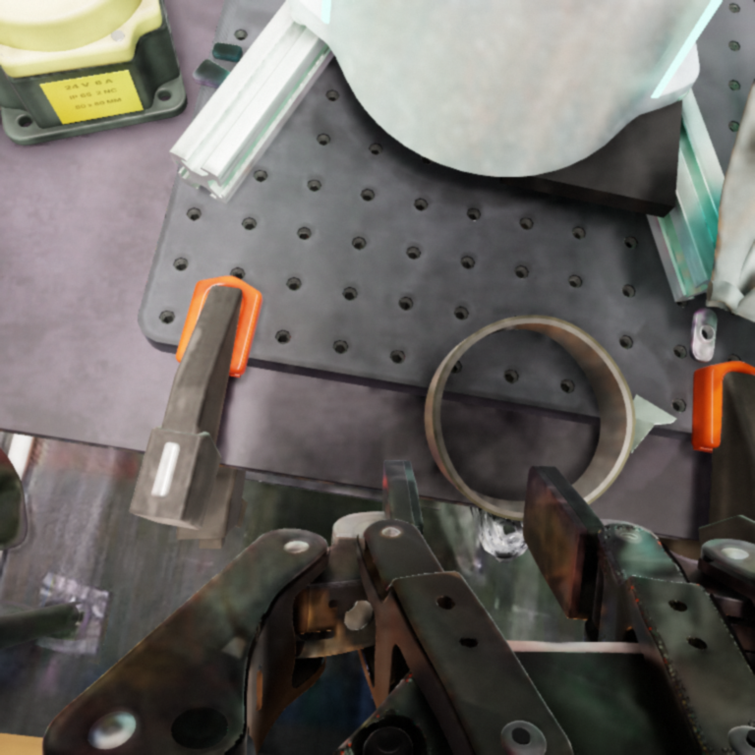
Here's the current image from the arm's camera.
TCP delta to the small oblong metal plate at pixel (698, 353) - 125 millimetres right; 16 millimetres up; 114 millimetres forward
lateral and vertical gripper move to the surface at (206, 274) - 95 millimetres left; 51 millimetres up
Wrist image vertical direction from the gripper's centerline for the surface at (751, 157) - Up
